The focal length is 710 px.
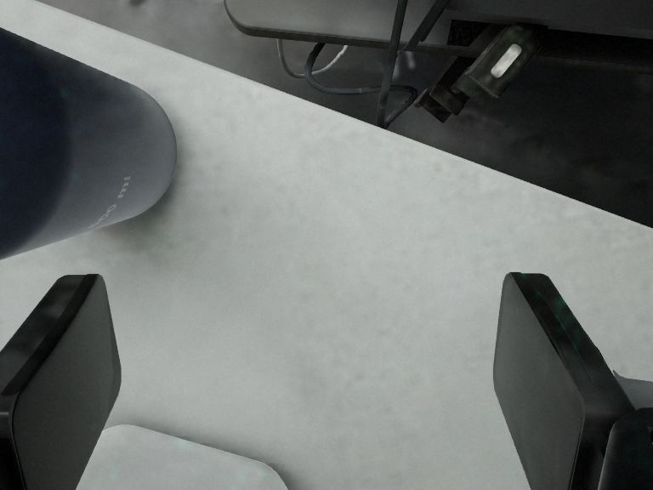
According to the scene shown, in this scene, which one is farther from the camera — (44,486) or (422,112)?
(422,112)

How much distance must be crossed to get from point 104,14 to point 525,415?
1.243m

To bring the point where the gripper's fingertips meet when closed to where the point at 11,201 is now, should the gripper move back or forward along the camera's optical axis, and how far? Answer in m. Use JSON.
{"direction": "forward", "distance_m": 0.064}

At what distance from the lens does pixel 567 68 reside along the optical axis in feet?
4.038

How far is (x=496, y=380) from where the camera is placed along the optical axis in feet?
0.384

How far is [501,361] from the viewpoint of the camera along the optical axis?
114mm

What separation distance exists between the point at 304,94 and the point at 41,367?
3.845 feet

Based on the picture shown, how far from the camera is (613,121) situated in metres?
1.243

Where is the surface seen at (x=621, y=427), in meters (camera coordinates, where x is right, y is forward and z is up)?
(0.030, 0.071, -0.018)

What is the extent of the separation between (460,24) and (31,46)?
25.8 cm

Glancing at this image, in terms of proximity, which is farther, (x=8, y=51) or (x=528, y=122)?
(x=528, y=122)

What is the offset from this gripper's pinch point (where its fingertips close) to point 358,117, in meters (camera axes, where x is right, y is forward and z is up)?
(0.058, 1.111, 0.231)

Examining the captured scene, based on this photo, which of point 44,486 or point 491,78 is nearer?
point 44,486

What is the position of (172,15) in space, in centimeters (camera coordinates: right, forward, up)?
(-26.1, 120.4, 38.7)

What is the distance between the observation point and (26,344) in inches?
3.54

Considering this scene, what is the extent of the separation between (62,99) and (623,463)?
7.03 inches

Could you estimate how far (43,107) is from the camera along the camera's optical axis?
0.620 ft

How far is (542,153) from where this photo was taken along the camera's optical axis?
1247mm

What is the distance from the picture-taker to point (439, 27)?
0.397 meters

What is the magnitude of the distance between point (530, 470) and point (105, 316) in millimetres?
67

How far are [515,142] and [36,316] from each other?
1.220 meters

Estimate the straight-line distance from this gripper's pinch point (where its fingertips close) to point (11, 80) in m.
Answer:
0.112

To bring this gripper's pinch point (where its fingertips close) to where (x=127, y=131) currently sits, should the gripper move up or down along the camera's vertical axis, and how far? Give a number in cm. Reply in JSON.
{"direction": "up", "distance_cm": 5.3}

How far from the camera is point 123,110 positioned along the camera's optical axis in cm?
26.8

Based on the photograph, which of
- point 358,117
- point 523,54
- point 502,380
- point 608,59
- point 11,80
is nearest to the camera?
point 502,380

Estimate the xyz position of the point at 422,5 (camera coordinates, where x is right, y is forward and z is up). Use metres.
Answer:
(0.053, 0.395, 0.133)

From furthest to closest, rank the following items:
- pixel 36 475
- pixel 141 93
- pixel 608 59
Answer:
pixel 608 59 > pixel 141 93 > pixel 36 475
